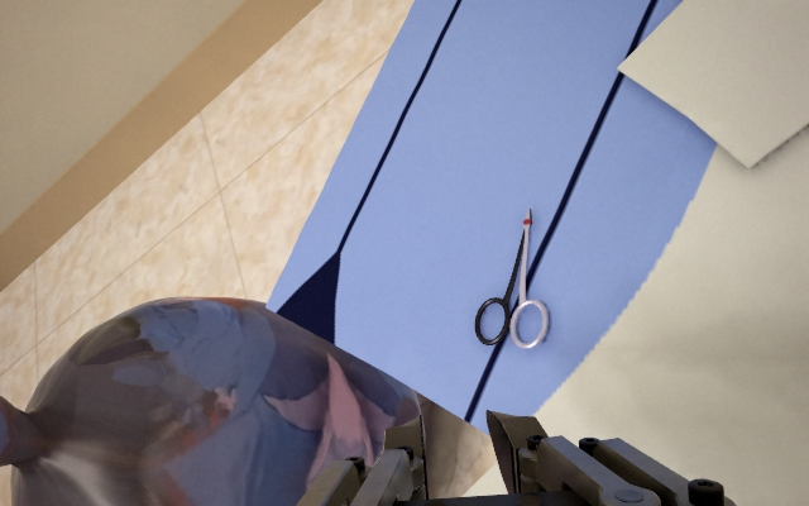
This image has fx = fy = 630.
How big is the gap between the gripper tips and the scissors?
A. 2.2 inches
B. 3.6 inches
Answer:
B
What lateral and vertical jog brings the TCP onto the line toward the spot at pixel (702, 103)?
A. right: 4.9 inches / down: 5.1 inches
B. left: 4.9 inches / down: 5.1 inches
C. right: 4.9 inches / up: 5.1 inches
D. left: 4.9 inches / up: 5.1 inches
Answer:
C
On the wrist camera, does the arm need to shift up or down to be pointed dead at the spot at pixel (529, 249)?
A. down
B. up
Answer:
B
What distance separates the spot at pixel (702, 103) from the camera?
A. 11.7 inches
B. 5.8 inches
C. 23.8 inches
Answer:
A
